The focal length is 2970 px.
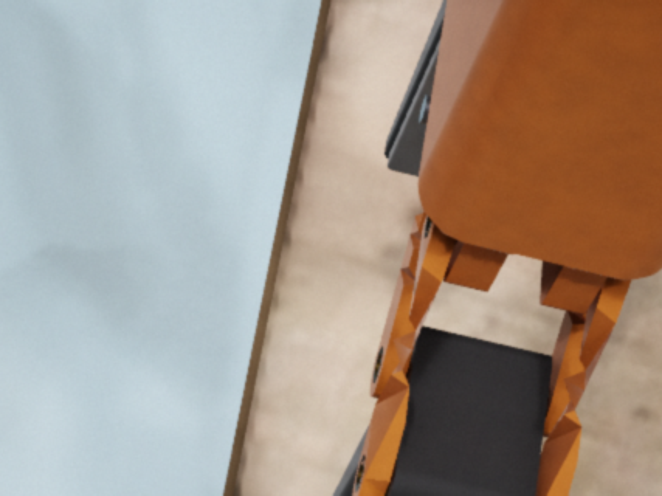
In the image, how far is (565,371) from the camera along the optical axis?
463 millimetres

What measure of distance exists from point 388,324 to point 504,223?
45 mm

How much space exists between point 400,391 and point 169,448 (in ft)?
0.423

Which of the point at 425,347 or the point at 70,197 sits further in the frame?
the point at 70,197

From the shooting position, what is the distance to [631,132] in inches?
15.77

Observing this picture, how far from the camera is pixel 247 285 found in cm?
58.8

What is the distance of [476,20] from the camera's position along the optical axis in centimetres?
41.3

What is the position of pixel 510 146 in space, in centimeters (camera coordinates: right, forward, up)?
(2.5, 40.8, 1.4)

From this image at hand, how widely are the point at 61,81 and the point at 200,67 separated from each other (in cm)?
2.9

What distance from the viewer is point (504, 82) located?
0.398m

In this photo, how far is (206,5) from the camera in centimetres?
61.6

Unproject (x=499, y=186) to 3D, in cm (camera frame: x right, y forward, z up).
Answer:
(2.4, 41.8, 0.9)

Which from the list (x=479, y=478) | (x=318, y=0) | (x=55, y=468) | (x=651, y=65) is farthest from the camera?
(x=318, y=0)

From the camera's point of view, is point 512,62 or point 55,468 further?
point 55,468

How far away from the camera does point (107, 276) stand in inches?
23.21

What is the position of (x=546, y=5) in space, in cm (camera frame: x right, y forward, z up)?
(2.8, 38.0, 3.1)

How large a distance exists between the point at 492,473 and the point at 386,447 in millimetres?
18

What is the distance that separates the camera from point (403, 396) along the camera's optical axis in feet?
1.478

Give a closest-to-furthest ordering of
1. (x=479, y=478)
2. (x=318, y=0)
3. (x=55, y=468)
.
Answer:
1. (x=479, y=478)
2. (x=55, y=468)
3. (x=318, y=0)

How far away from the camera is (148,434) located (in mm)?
574

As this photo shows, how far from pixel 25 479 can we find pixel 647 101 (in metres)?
0.214

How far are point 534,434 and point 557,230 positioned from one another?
0.047 meters

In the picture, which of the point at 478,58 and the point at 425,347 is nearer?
the point at 478,58
